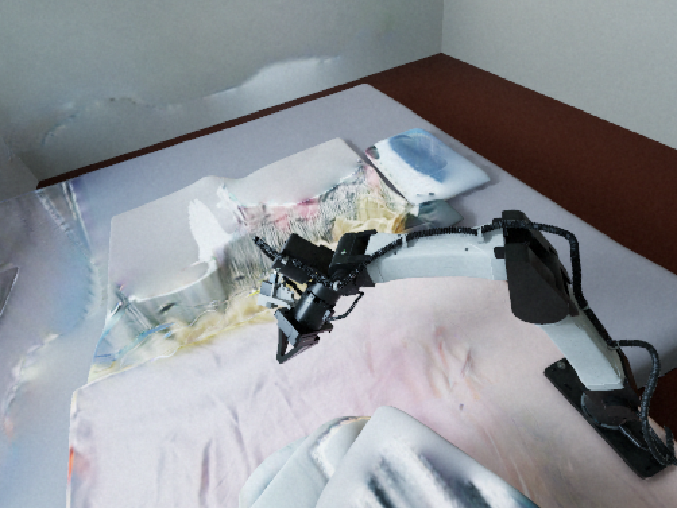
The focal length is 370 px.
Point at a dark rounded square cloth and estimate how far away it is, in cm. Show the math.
Location: (441, 218)
Endpoints: (403, 217), (458, 212)
Size in pixels = √((458 - 403)² + (217 - 212)²) = 55 px
True size ≈ 16.7 cm
Depth = focal length × true size / size in pixels = 370 × 16.7 / 55 = 112.3 cm
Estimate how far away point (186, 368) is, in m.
0.844
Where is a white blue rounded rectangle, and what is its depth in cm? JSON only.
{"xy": [422, 159], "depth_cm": 132.4}
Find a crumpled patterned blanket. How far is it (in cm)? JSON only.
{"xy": [144, 352], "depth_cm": 90.6}
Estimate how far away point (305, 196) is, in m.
1.300
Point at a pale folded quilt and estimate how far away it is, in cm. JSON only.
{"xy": [302, 470], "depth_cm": 55.2}
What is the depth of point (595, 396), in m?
0.572
